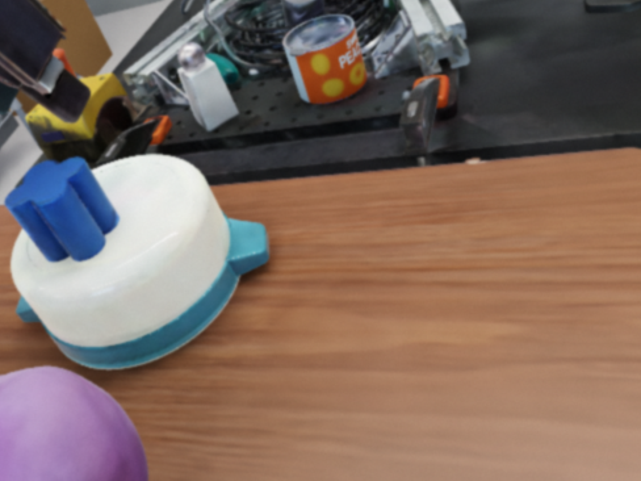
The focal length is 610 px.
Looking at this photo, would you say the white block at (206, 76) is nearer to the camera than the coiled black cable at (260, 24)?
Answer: yes
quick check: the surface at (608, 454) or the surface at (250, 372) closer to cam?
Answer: the surface at (608, 454)
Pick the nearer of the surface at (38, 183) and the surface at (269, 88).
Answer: the surface at (38, 183)
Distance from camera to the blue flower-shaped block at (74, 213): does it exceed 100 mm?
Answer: yes
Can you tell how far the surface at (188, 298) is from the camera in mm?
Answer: 322 mm
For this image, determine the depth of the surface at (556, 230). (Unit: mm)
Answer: 325 mm
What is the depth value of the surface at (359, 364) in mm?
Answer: 296 mm
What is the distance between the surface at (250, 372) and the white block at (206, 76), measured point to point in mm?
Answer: 316 mm
